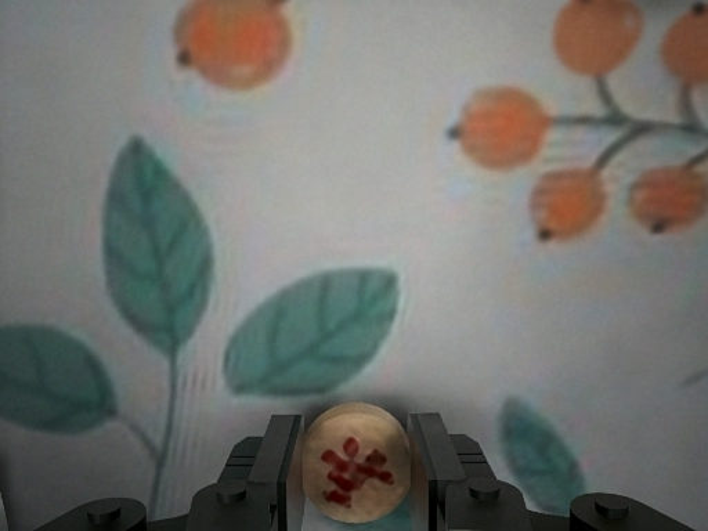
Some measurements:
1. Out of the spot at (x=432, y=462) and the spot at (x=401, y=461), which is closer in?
The spot at (x=432, y=462) is closest.
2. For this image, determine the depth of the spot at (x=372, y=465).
Roughly 14.8 cm from the viewpoint.
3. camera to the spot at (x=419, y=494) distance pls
Roughly 13.0 cm.
